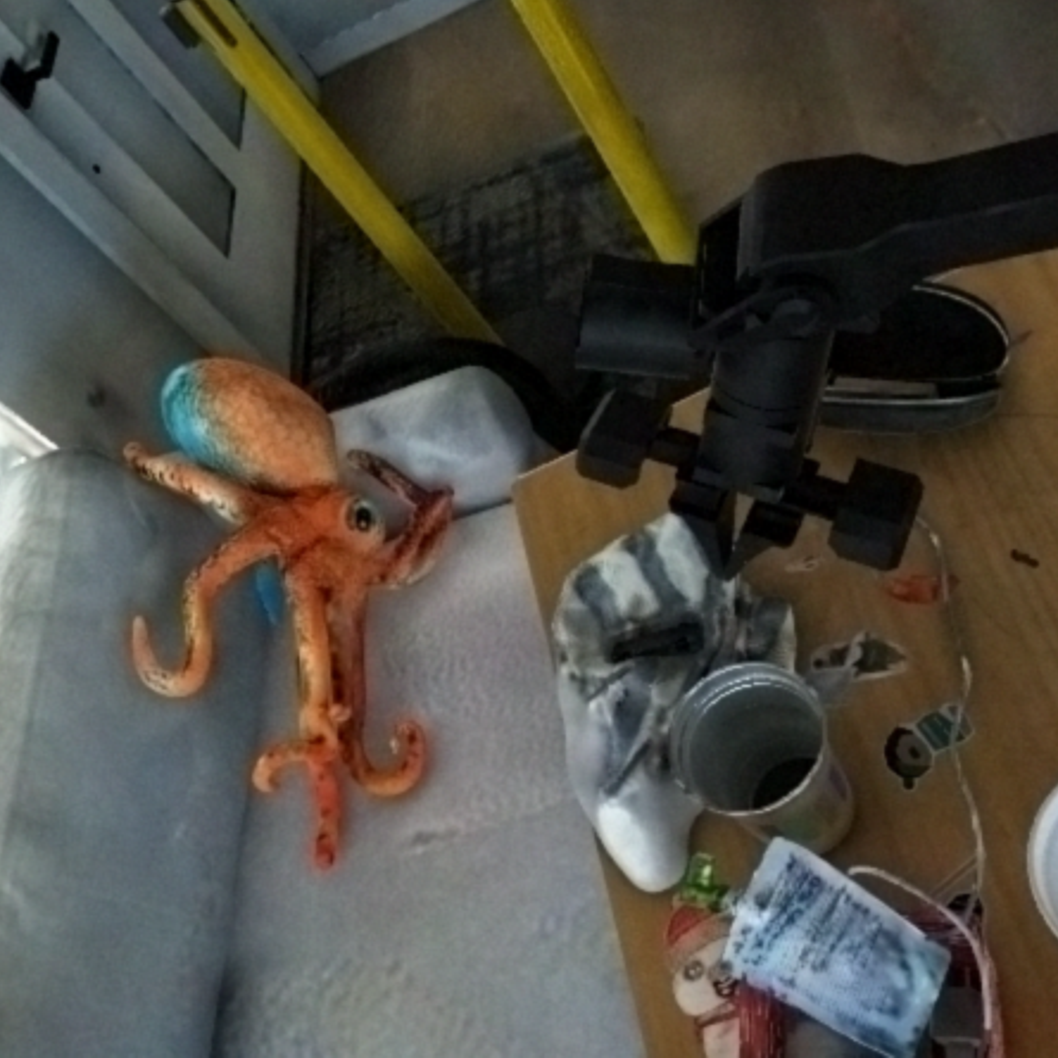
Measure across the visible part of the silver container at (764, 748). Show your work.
Actual span ≈ 12.9 cm
Edge pixels: (681, 701), (853, 799)
Span in the image = √((853 - 681)² + (799 - 701)²) = 198 px
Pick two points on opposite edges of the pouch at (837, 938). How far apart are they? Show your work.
Actual span ≈ 7.5 cm
Edge pixels: (802, 1010), (863, 889)
Span in the image = √((863 - 802)² + (1010 - 889)²) = 136 px
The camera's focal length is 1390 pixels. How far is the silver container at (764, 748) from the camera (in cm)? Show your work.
Distance = focal length × actual span / span in the image = 1390 × 12.9 / 198 = 90.6 cm
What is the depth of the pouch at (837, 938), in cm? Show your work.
Distance = focal length × actual span / span in the image = 1390 × 7.5 / 136 = 76.7 cm
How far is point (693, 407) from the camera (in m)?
1.132
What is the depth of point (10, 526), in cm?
180.3
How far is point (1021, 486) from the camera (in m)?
0.953
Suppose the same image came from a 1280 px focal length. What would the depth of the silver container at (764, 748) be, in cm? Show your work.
Distance = focal length × actual span / span in the image = 1280 × 12.9 / 198 = 83.4 cm
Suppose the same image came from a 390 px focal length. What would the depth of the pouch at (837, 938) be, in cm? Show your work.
Distance = focal length × actual span / span in the image = 390 × 7.5 / 136 = 21.5 cm
